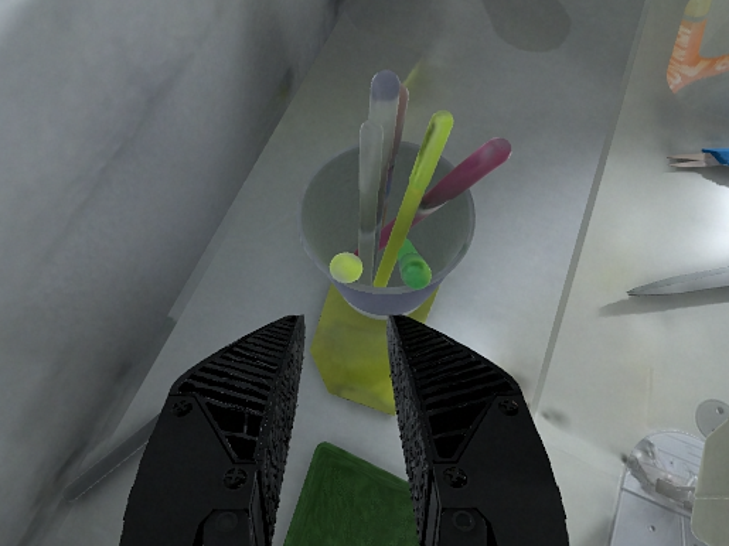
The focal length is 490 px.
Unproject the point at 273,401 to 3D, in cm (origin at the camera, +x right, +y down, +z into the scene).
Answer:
(-2.1, 3.0, 11.5)

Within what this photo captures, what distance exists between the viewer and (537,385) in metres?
0.318

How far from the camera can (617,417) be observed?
0.303 m

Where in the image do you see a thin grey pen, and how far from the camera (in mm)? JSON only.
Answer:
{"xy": [109, 464], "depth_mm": 281}

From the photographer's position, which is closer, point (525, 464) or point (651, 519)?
point (525, 464)

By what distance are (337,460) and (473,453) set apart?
20.0cm

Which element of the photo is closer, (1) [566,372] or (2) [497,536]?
(2) [497,536]

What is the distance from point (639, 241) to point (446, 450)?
0.966 feet

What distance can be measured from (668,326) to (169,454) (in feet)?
1.057

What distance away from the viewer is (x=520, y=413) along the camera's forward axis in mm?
114

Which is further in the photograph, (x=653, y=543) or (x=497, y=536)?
(x=653, y=543)

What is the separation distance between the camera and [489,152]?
0.678ft

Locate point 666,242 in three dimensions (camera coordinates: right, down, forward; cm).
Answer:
(20.5, -2.1, 34.3)

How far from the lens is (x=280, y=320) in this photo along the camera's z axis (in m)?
0.155

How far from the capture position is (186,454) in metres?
0.101

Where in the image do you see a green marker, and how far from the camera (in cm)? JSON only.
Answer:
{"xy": [411, 269], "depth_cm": 21.4}

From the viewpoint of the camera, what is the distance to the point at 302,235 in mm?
231

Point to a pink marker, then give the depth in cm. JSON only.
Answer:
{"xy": [466, 174], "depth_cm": 22.1}

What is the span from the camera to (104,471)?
28.0 cm

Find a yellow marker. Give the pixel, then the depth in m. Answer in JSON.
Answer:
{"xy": [419, 184], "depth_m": 0.233}

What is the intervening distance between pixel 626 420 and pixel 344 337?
17.6cm
